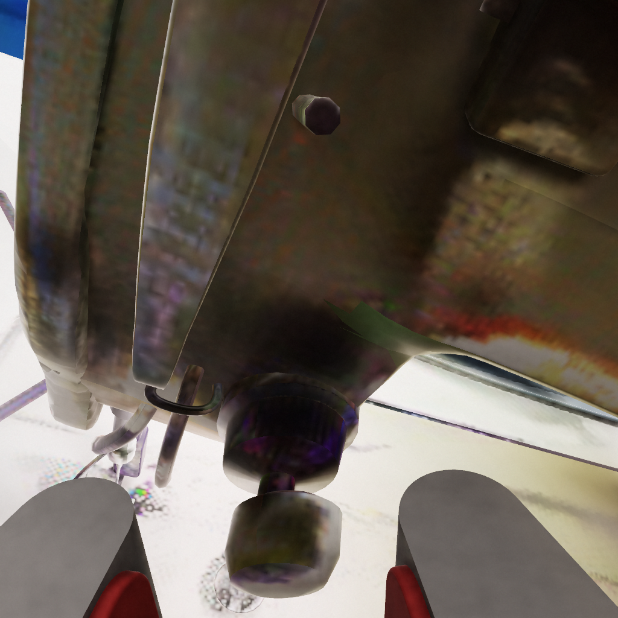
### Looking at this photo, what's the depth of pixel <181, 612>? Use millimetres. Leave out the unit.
210

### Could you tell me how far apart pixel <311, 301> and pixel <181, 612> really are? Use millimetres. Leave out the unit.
157

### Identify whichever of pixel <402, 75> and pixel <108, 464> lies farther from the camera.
pixel <108, 464>

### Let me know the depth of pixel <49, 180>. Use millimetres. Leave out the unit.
95

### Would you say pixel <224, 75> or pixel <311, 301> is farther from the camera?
pixel <311, 301>

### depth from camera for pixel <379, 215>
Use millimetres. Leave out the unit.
92

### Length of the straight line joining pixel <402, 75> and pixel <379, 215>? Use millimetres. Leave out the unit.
20

